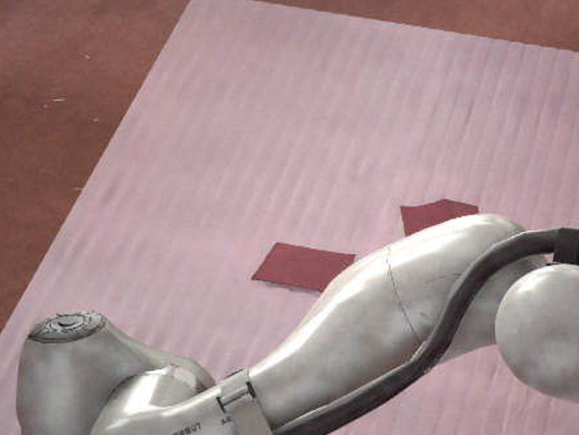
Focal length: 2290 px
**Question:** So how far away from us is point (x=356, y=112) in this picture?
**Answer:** 3.10 meters

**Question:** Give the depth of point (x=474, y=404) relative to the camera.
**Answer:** 2.56 meters

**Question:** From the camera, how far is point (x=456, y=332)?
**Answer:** 1.89 meters

